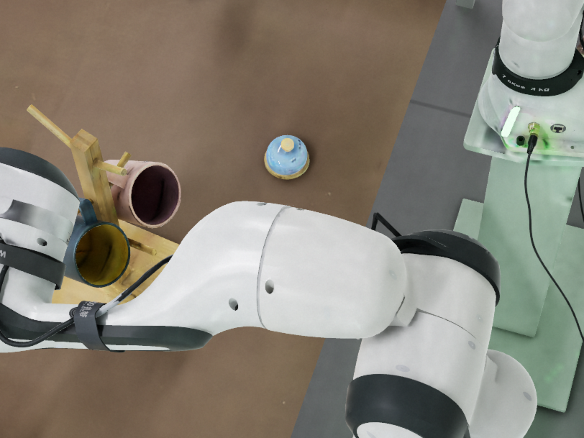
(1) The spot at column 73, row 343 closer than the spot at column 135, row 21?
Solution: yes
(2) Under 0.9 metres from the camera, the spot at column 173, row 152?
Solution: no
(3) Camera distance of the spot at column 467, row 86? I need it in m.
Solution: around 3.00 metres
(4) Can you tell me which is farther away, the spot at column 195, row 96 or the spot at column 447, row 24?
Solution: the spot at column 447, row 24
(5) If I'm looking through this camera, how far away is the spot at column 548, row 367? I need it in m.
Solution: around 2.63 metres
